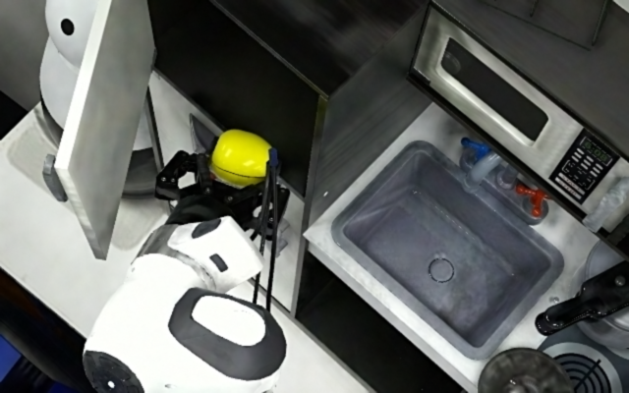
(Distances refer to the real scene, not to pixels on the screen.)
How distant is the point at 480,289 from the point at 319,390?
0.49 metres

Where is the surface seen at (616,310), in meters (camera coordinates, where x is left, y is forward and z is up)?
(-0.346, 1.216, -0.131)

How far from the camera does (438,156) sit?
1.39m

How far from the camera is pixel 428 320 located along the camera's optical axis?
51.31 inches

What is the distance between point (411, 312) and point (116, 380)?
467 millimetres

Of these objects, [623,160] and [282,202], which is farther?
[282,202]

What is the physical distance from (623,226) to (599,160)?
0.09 metres

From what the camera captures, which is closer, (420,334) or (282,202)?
(282,202)

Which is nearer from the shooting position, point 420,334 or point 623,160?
point 623,160

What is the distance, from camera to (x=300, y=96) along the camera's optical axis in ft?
4.31

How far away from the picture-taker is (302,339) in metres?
1.82

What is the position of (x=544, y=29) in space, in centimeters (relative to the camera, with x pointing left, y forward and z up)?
(-22.4, 103.1, 16.2)

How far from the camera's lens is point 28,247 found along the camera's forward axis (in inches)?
73.03

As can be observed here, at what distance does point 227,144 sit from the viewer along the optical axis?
117.7 cm

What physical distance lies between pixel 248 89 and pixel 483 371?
44.8cm

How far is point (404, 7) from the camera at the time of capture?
103.7cm

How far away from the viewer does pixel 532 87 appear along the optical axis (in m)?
1.04
